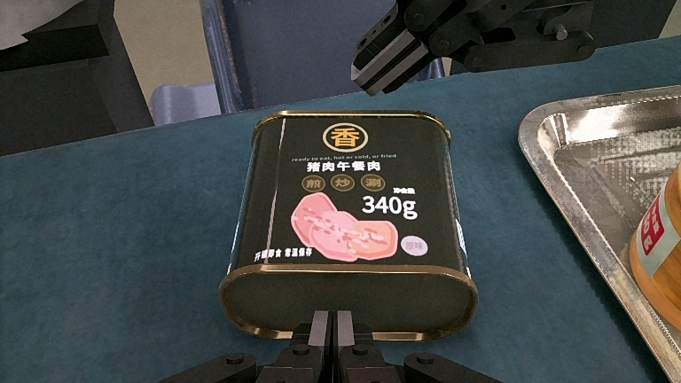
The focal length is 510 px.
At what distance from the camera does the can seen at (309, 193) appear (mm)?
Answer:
208
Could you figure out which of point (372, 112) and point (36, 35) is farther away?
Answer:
point (36, 35)
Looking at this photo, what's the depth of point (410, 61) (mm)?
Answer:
243
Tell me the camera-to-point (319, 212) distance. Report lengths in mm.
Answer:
201
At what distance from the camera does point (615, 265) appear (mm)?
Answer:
223
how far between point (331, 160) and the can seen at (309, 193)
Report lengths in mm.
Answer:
21
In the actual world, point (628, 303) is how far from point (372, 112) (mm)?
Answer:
136
